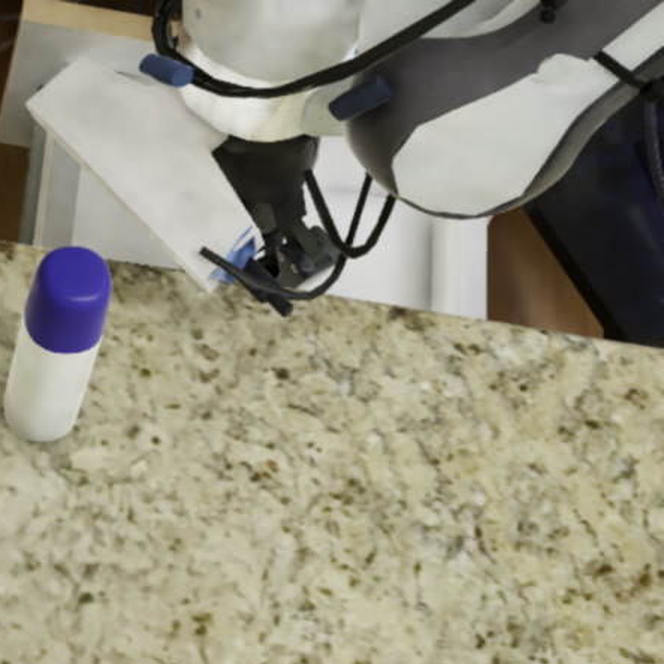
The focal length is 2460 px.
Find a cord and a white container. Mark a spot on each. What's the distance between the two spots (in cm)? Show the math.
Cord: at (654, 163), depth ≈ 142.7 cm
White container: at (54, 409), depth ≈ 113.7 cm
Gap across the image ≈ 35.9 cm
Depth gap = 142.7 − 113.7 = 29.0 cm
Total distance = √(gap across the image² + depth gap²) = √(35.9² + 29.0²) = 46.1 cm
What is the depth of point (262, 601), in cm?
114.4
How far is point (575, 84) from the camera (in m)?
1.026
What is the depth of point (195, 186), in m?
1.165
